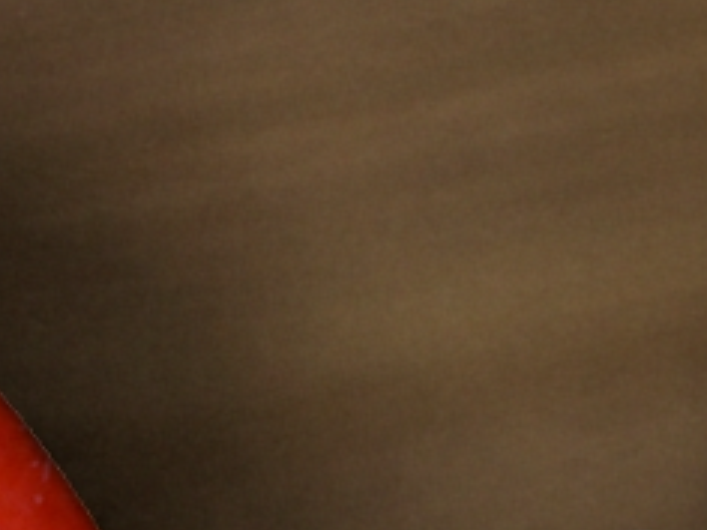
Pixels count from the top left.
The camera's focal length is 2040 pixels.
estimated depth of the spot at pixel (283, 396) - 215 mm.
the spot at pixel (666, 79) distance from viewpoint - 200 mm.
measured distance the spot at pixel (699, 247) to the spot at pixel (4, 232) - 71 mm.
